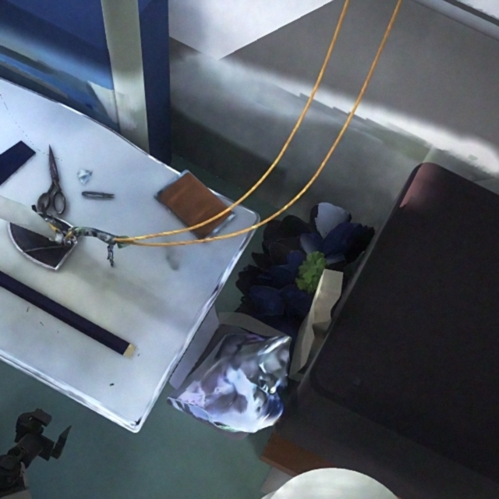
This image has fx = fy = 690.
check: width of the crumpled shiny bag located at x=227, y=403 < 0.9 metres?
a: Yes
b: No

a: Yes

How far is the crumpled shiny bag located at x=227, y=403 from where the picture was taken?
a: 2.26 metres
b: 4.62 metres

a: 2.26 metres

